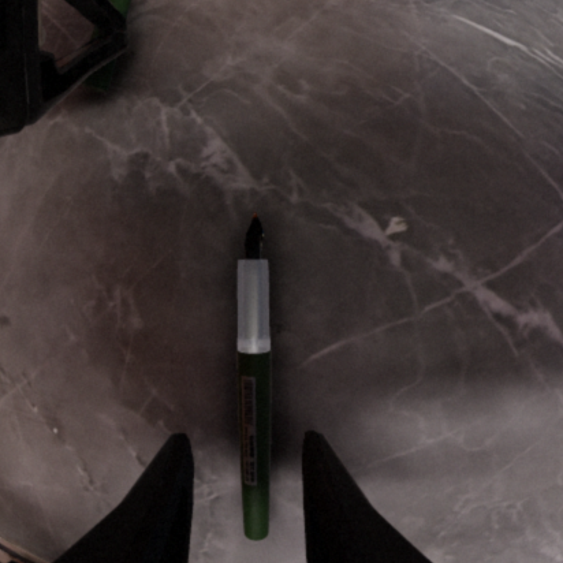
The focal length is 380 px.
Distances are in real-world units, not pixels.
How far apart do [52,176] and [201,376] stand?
11.7 centimetres

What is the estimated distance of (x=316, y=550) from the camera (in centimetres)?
7.7

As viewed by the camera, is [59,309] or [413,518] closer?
[413,518]

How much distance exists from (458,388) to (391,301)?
0.134 ft

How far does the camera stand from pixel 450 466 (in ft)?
0.397

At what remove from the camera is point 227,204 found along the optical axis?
5.27 inches

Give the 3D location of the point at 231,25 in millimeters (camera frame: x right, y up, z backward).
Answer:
(-19, 107, -130)

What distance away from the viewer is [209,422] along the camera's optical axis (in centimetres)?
13.9

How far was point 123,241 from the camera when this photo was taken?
0.143 m

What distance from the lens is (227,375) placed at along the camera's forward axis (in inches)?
5.37

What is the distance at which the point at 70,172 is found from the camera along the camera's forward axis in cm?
14.8

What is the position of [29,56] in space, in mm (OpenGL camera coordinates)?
(-56, 51, -60)

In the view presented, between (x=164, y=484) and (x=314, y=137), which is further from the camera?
(x=314, y=137)

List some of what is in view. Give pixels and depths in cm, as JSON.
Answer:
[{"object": "pen", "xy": [256, 439], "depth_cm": 12.2}]

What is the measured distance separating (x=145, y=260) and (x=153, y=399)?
5.7cm

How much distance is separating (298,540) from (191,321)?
0.104 metres

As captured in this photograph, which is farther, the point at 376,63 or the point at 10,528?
the point at 10,528

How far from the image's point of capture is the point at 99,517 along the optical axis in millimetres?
155
